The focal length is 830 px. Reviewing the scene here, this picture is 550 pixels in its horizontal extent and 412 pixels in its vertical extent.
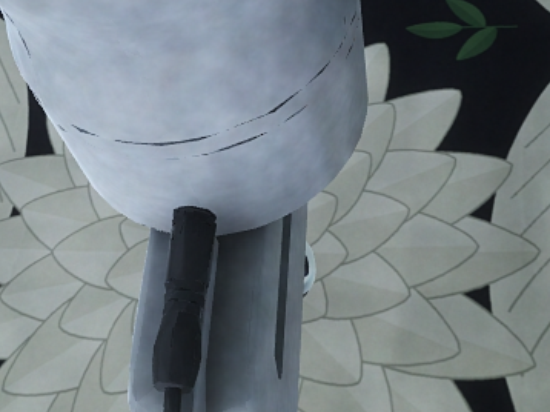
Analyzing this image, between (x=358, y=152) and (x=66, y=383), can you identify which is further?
(x=358, y=152)

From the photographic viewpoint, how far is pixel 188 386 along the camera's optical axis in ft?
0.624

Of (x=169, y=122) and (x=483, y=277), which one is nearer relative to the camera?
(x=169, y=122)

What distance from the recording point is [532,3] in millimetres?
479

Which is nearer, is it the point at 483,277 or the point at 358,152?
the point at 483,277

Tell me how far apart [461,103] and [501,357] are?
145 mm

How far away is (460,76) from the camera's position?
461 mm

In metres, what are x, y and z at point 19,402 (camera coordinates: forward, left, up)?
(0.403, 0.125, -0.095)

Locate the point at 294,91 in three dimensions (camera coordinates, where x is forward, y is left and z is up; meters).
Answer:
(0.184, -0.004, 0.026)

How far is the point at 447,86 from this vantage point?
459 millimetres

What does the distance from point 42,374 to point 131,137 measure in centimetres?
25.9

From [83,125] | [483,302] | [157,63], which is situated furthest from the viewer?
[483,302]

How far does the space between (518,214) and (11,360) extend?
0.865 feet

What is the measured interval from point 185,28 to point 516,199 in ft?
0.972

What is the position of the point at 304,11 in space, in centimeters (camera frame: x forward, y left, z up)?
(17.5, -0.6, 4.1)

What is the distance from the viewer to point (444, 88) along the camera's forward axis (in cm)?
45.9

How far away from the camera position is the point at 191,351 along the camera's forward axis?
7.58 inches

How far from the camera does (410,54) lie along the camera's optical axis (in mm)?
473

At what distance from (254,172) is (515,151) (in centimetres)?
26.7

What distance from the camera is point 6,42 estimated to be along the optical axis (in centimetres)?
52.8

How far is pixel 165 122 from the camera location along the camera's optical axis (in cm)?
17.8

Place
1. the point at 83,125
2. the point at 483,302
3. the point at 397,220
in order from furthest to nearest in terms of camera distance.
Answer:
the point at 397,220 > the point at 483,302 > the point at 83,125

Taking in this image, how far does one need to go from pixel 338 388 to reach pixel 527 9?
24.7cm
